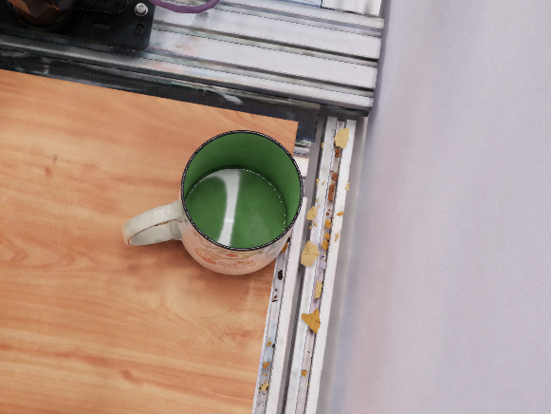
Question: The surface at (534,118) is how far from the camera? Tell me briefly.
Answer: Close to 24 in.

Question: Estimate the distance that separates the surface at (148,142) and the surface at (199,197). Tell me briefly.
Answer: About 3 in.

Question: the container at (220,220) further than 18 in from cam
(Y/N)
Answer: Y

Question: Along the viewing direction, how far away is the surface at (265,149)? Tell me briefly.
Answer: 42 in or so.

